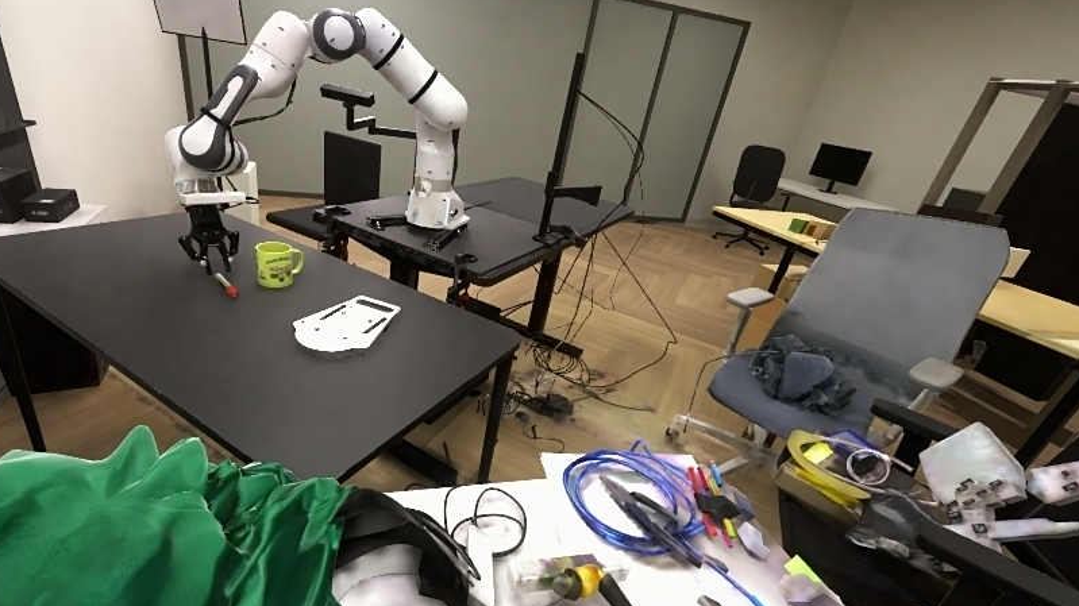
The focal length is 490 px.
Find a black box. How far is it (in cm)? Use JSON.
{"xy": [54, 200], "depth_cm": 175.1}
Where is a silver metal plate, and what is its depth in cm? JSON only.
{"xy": [311, 335], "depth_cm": 104.3}
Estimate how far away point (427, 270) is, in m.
1.487
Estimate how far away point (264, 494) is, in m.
0.585
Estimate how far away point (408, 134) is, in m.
1.830
